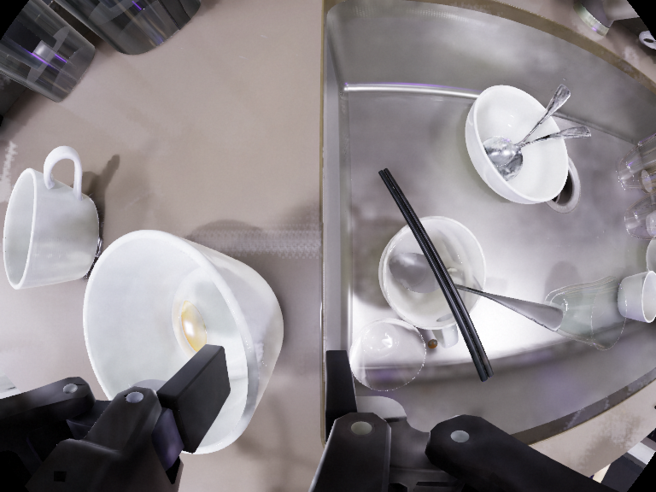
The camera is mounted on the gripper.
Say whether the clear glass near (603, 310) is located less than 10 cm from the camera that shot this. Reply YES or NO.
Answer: NO.
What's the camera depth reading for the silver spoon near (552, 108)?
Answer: 24.3 cm.
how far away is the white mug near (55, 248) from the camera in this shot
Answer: 11.3 cm.
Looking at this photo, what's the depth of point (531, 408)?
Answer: 17.4 cm.
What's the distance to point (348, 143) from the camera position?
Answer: 33.4 cm.
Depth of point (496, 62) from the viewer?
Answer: 24.8 cm.
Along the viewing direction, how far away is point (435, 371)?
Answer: 29.6 cm.
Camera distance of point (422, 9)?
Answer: 19.4 cm.
